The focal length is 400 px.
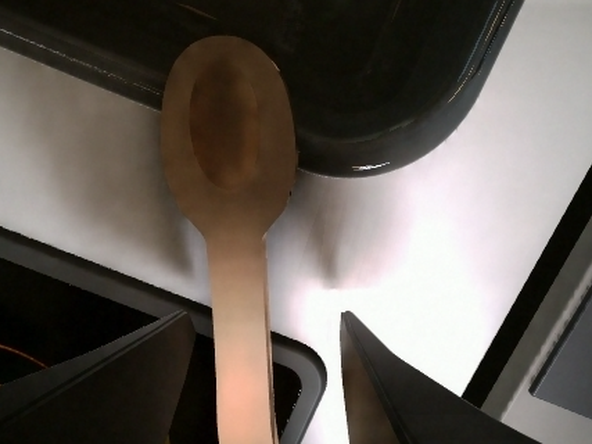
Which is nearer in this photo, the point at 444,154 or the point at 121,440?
the point at 121,440

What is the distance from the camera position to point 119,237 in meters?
0.129

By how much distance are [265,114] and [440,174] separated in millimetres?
54

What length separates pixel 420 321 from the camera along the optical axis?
127 millimetres

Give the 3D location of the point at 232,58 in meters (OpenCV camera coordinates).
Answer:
(-0.016, -0.041, 0.100)

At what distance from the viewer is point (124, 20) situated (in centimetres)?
16.0

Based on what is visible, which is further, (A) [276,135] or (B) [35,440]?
(A) [276,135]

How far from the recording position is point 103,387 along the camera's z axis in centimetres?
6.9

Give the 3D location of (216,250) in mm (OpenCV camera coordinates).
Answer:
(-22, 8, 113)

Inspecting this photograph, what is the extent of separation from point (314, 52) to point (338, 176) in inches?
3.06

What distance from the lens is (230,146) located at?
11.0cm

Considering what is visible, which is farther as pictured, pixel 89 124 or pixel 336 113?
pixel 336 113

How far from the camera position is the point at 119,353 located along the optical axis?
0.076 meters

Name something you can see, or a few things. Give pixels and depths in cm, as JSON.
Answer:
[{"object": "wooden spoon", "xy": [223, 110], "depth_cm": 10.8}]

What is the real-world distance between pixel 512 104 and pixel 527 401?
0.789 feet

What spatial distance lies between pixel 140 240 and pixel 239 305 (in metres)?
0.040

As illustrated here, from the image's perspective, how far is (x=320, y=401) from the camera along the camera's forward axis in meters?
0.136

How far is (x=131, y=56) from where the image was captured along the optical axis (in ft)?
0.393
